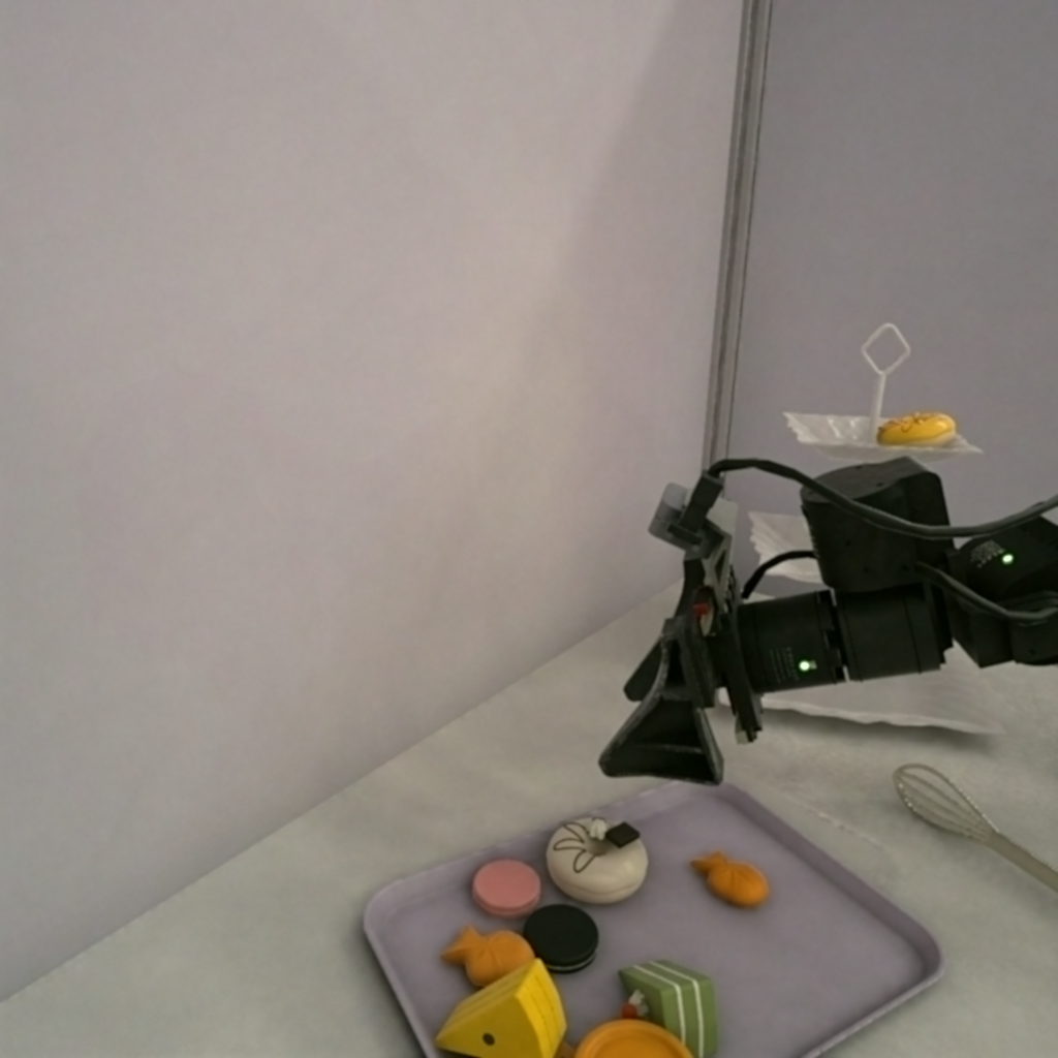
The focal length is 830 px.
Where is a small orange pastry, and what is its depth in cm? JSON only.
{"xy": [747, 890], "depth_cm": 54.3}
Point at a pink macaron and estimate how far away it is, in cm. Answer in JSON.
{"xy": [503, 884], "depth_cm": 54.8}
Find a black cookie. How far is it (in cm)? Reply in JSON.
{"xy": [563, 945], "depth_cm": 50.0}
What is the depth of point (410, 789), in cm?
66.7
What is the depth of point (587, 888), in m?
0.539
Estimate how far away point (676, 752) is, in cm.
50.8
